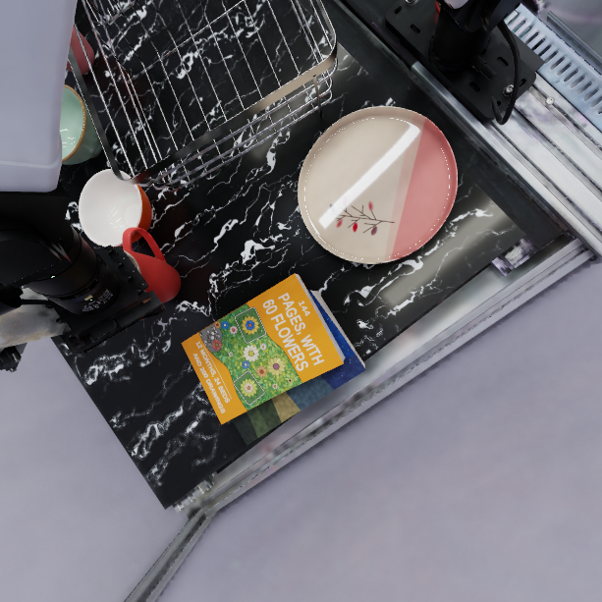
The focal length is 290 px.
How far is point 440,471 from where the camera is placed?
22.6 cm

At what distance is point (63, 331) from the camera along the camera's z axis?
0.30 metres

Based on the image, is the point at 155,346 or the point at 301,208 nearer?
the point at 301,208

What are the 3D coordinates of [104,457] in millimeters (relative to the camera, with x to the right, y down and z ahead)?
(-340, 269, 494)

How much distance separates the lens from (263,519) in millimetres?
376

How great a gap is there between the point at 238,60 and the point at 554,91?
43.1 cm

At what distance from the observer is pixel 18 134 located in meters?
0.13

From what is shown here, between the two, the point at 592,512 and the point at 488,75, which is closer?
the point at 592,512

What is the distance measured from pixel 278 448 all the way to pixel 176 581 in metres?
0.21

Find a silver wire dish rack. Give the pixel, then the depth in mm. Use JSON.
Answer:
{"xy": [85, 94], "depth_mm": 376}

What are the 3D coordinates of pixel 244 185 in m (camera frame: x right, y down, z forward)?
(-0.089, -0.181, 0.445)

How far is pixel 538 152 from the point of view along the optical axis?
1.154 feet

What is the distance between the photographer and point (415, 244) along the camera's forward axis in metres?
0.39

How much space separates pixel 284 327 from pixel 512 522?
0.28 m

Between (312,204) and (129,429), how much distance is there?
1.643 feet

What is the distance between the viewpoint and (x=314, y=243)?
1.385 ft

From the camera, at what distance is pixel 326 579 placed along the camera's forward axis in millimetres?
211

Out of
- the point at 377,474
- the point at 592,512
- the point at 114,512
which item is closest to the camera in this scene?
the point at 592,512
